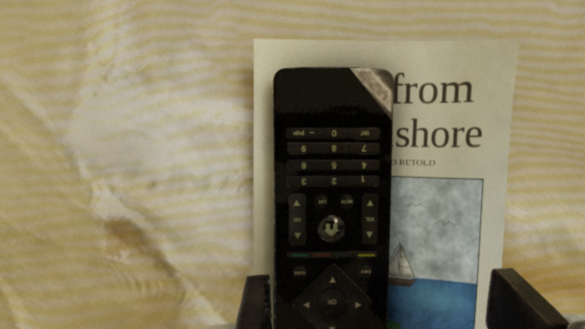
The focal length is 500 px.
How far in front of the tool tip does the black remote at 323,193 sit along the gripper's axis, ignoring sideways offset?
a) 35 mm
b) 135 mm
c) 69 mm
c
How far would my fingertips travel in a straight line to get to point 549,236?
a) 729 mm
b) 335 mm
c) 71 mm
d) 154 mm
d
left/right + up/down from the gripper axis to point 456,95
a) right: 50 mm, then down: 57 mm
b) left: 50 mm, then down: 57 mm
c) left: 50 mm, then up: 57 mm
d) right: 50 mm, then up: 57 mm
d
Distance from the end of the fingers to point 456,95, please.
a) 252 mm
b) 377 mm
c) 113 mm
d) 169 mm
c
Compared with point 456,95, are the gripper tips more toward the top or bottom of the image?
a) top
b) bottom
b
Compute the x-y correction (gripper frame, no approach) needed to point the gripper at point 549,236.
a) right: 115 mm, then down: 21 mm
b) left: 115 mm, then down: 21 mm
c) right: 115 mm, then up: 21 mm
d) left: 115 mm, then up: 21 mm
a
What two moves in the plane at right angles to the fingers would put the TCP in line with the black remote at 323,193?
Left: 13 mm, then up: 15 mm.
